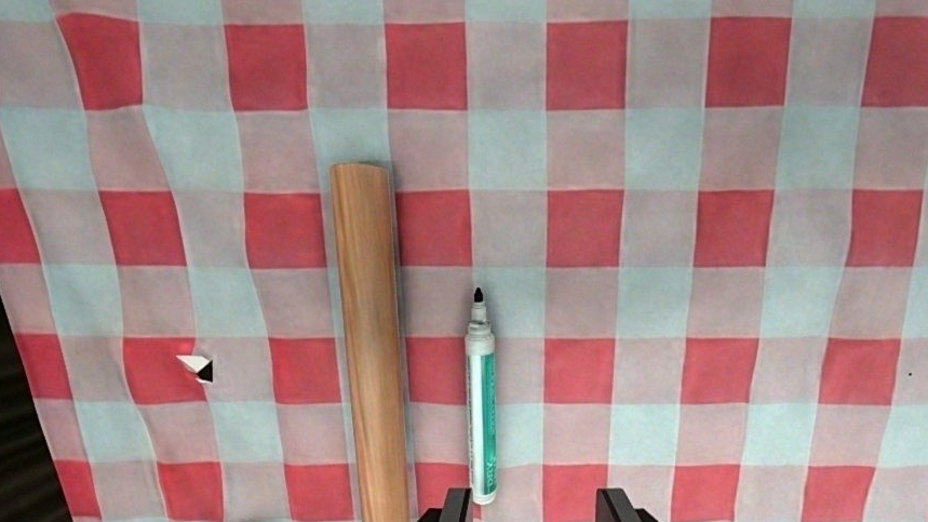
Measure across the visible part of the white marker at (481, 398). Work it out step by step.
True size ≈ 12.5 cm
Edge pixels: (478, 287), (484, 504)
Size in pixels = sqrt((484 - 478)^2 + (504 - 287)^2) = 217 px
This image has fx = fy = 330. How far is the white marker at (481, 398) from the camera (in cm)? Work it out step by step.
Distance from the camera = focal length * true size / size in pixels = 330 * 12.5 / 217 = 19.0 cm
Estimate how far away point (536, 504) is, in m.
0.208
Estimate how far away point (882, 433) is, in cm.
19.6
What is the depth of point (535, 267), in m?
0.183
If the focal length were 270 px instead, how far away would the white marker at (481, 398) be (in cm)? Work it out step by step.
Distance from the camera = focal length * true size / size in pixels = 270 * 12.5 / 217 = 15.6 cm
